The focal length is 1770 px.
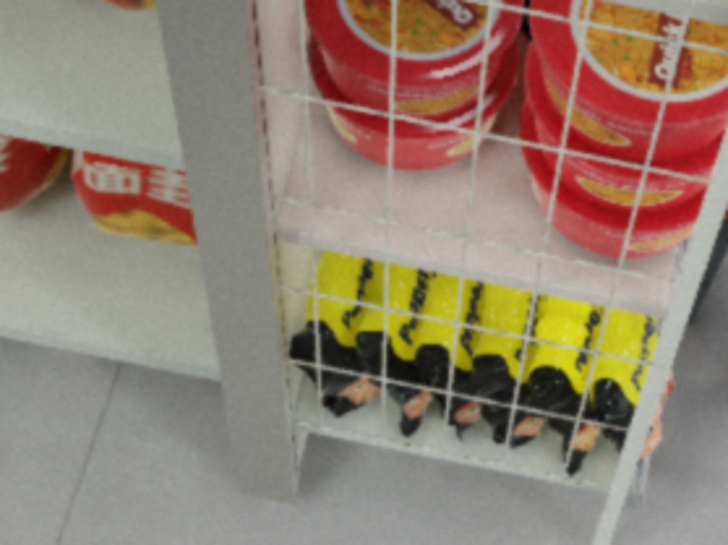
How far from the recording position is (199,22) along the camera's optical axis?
41.92 inches

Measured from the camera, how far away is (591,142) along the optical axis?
1.186m

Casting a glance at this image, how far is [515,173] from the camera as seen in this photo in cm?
134.3

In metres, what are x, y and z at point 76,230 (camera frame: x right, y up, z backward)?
(-0.277, 0.040, -1.754)

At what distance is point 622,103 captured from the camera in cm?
113.1

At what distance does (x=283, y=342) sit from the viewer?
1.459m

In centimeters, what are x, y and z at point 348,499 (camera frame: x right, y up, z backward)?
(-1.6, -22.5, -174.8)

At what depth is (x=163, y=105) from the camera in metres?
1.368

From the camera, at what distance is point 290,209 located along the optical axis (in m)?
1.327

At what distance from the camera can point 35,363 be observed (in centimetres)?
182.0

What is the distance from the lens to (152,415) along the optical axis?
5.880 ft

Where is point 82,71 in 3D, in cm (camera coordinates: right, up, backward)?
(-21.4, 15.3, -138.3)

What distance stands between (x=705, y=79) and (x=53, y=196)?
823mm
